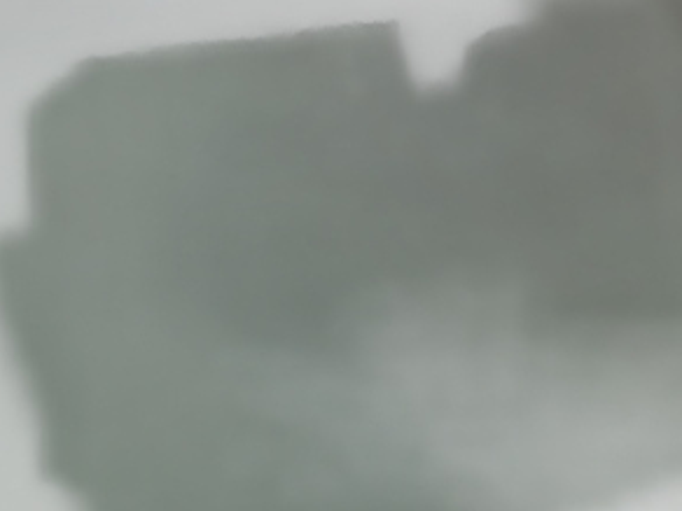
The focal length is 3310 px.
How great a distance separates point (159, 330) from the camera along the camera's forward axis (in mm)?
357

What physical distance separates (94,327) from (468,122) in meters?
0.050

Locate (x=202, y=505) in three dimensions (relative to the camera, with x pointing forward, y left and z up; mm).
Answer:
(341, 14, -26)

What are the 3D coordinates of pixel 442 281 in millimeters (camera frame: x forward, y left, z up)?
(359, -11, -3)

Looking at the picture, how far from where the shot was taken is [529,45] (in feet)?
1.257

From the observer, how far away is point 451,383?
0.349 meters

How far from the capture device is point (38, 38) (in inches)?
15.35

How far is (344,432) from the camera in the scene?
34.6 cm

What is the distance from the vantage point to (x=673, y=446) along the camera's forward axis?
341 mm

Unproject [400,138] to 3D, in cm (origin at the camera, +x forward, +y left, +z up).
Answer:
(37.4, -0.7, 1.3)

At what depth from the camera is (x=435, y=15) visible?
15.26 inches

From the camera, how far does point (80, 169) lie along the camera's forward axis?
14.76 inches

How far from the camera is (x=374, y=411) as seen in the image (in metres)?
0.347
